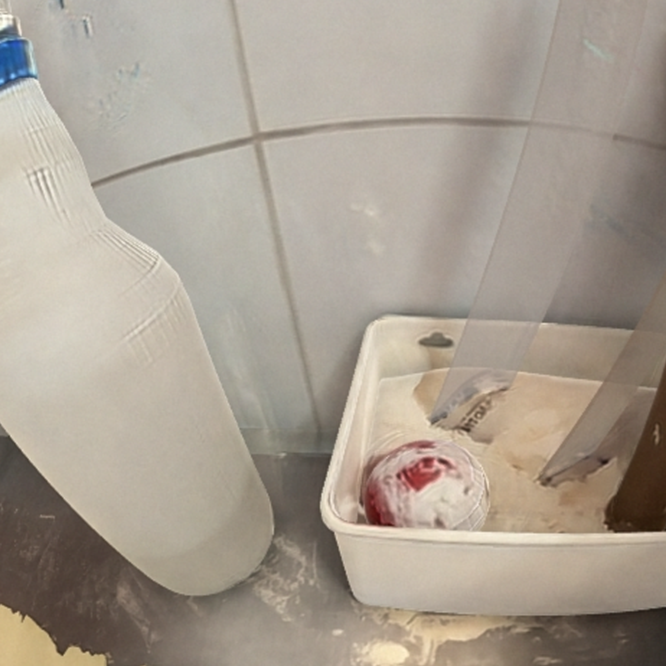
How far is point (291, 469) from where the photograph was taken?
24.4cm

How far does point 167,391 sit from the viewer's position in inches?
4.66

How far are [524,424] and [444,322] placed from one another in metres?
0.07

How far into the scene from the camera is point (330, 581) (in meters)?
0.18

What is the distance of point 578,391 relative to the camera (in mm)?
179

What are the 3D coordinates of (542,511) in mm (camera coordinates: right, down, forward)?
(91, 74, 149)

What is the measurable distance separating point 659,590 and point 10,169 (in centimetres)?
27.5

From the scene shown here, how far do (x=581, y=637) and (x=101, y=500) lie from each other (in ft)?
0.71

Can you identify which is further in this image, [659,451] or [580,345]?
[580,345]

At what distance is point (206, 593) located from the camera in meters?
0.17

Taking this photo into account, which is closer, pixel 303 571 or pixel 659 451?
pixel 659 451

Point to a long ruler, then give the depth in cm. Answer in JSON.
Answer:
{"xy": [575, 154], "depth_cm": 12.3}

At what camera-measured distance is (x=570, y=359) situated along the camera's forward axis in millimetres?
194

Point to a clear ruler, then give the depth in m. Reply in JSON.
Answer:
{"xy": [573, 446], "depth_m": 0.154}

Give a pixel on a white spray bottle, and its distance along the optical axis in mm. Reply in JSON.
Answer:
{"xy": [54, 359], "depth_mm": 92}

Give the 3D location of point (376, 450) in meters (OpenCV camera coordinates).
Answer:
(0.020, 0.054, 0.185)

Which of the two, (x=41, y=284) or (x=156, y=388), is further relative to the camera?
(x=156, y=388)

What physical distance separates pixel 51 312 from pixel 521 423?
185 millimetres

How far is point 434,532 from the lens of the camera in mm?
111

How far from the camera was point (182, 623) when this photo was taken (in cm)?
16.6
